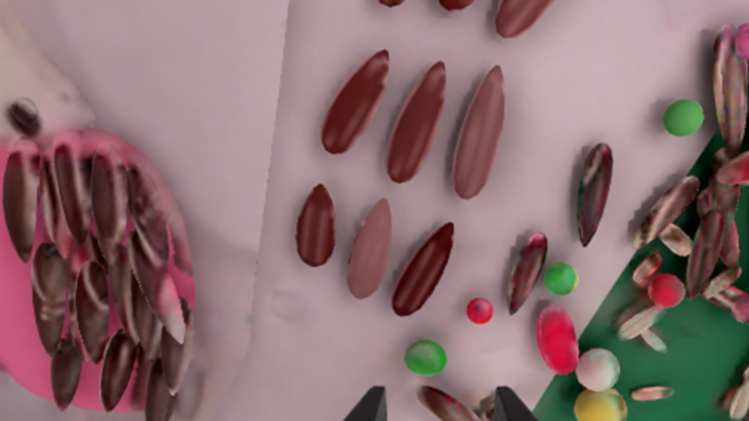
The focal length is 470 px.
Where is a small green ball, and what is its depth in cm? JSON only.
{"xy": [687, 119], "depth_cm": 9.9}
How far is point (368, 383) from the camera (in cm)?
13.5
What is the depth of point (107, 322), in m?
0.115
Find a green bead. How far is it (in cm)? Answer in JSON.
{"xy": [423, 356], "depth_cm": 12.2}
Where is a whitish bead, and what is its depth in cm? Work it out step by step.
Pixel: (601, 369)
Opposite edges: (575, 369), (619, 369)
Span in the image = 619 − 575 = 44 px
True span ≈ 1.1 cm
Distance from the camera = focal length × true span ÷ span in the image = 470 × 1.1 ÷ 44 = 11.8 cm
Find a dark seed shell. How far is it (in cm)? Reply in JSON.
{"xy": [534, 257], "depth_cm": 11.5}
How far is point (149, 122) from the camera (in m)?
0.105
